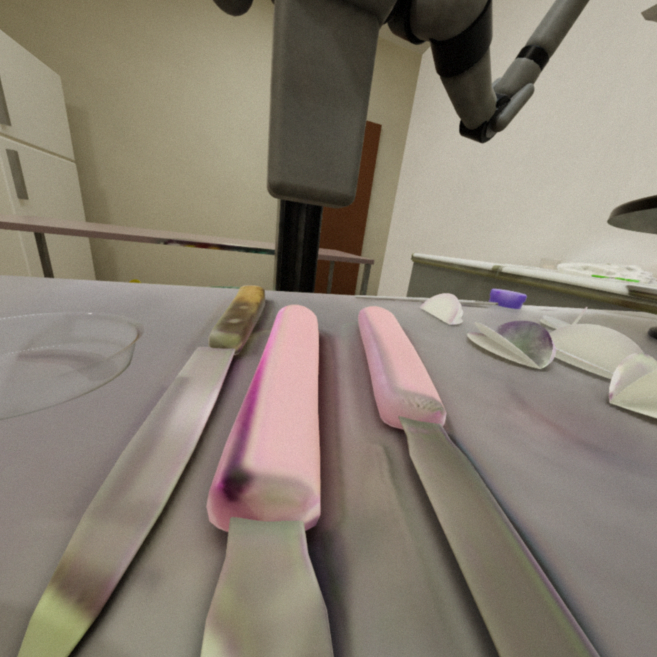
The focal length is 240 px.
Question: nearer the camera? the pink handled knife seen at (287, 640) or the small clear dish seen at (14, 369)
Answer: The pink handled knife.

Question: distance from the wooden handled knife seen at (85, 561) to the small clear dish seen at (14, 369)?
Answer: 0.085 metres.

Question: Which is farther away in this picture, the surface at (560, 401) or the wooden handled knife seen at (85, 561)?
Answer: The surface at (560, 401).

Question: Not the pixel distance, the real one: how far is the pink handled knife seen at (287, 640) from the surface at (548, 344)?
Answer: 0.180 metres.

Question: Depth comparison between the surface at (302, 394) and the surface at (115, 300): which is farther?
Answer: The surface at (115, 300).

